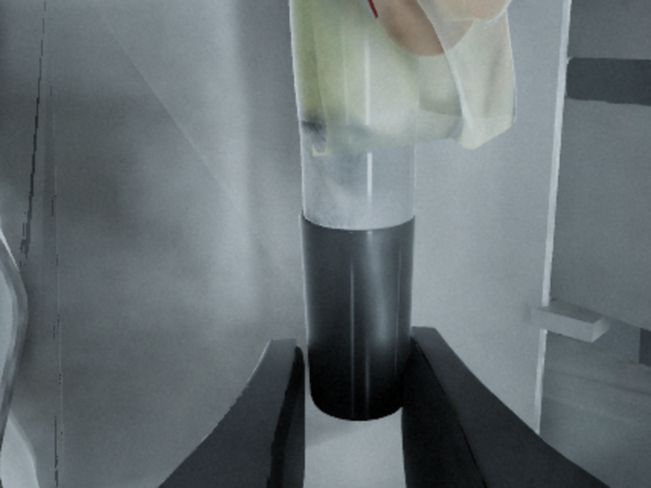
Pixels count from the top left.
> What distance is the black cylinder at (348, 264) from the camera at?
9.8 cm.
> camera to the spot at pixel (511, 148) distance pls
12.5 cm.
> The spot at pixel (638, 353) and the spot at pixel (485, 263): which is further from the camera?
The spot at pixel (638, 353).
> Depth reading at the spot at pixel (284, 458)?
8.7 cm.
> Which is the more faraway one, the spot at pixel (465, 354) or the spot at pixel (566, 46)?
The spot at pixel (465, 354).
